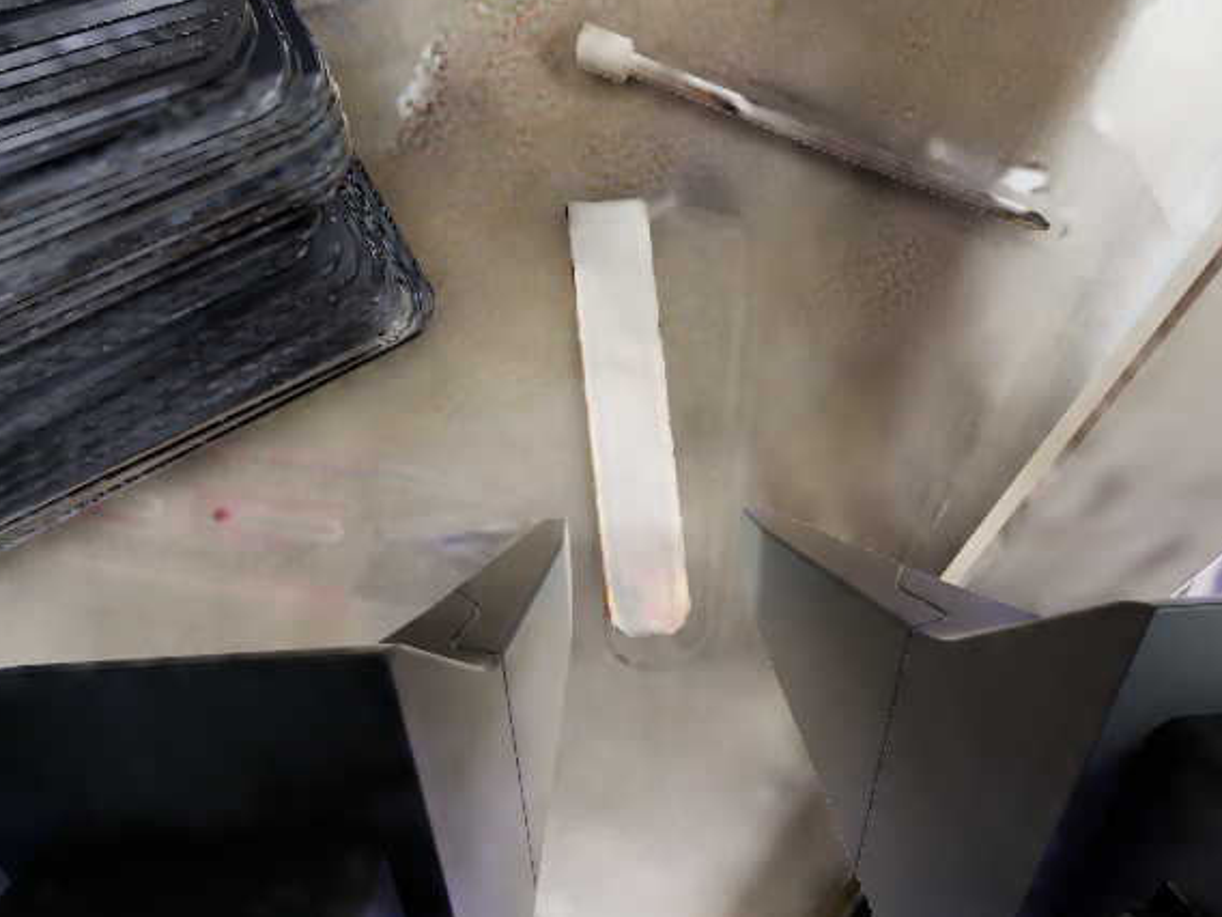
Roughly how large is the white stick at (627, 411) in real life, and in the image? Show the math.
Physical size ≈ 9.5 cm
Edges: (606, 200), (651, 634)
Apparent size = √((651 - 606)² + (634 - 200)²) = 436 px
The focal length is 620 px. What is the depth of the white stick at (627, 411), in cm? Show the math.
Distance = focal length × physical size / apparent size = 620 × 9.5 / 436 = 13.5 cm
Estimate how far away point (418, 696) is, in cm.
4.0
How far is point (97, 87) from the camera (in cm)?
6.4
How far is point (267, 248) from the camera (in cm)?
10.0
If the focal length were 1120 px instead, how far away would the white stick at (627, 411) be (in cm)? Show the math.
Distance = focal length × physical size / apparent size = 1120 × 9.5 / 436 = 24.4 cm
